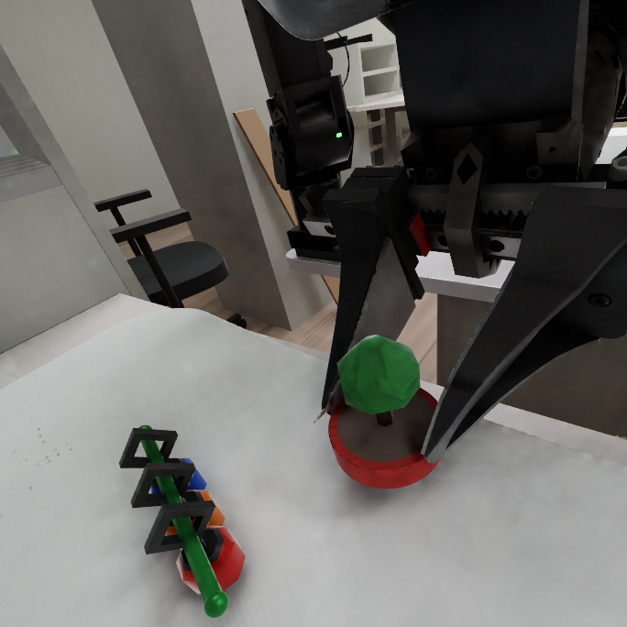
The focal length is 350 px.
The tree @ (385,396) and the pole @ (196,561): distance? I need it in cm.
6.3 cm
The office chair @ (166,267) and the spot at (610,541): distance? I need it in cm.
152.5 cm
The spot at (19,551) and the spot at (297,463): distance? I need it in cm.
10.5 cm
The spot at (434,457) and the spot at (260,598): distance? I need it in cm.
6.7 cm
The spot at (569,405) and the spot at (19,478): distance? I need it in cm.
53.7 cm
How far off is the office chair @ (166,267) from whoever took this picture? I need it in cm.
145.9 cm
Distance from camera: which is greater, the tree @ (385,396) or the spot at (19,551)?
the spot at (19,551)
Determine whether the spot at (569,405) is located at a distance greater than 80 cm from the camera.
no
